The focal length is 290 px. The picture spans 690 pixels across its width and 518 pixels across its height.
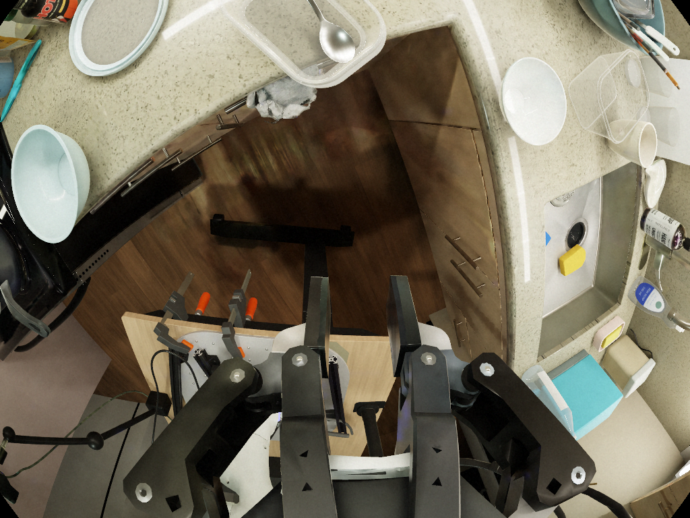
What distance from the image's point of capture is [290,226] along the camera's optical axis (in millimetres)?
1258

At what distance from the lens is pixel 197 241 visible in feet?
4.227

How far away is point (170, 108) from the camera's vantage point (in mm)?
304

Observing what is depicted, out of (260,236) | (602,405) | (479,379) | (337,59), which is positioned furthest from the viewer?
(260,236)

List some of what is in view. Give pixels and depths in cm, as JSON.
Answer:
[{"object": "spoon", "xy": [338, 50], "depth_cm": 29.5}, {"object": "white bowl", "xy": [540, 108], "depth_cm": 32.9}, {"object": "cabinet door", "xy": [435, 154], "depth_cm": 72.3}, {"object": "clear plastic container", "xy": [606, 110], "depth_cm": 34.4}, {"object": "blue bowl", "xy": [62, 193], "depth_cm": 31.5}]

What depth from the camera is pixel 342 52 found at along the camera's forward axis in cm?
29.7

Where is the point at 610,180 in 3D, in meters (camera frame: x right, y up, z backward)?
(0.751, 0.222, -0.544)

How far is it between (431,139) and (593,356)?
0.995m

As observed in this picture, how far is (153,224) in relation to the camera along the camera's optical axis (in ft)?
3.984

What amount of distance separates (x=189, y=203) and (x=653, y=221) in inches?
68.26

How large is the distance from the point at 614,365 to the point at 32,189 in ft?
5.615

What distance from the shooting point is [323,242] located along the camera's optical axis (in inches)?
46.48

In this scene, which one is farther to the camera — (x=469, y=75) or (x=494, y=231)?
(x=494, y=231)

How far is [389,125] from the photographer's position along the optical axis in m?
1.138

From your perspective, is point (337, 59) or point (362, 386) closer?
point (337, 59)

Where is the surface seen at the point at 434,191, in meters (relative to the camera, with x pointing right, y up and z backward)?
(0.292, 0.222, -0.891)

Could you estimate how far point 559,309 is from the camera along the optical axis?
30.84 inches

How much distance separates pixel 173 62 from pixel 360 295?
1.382 metres
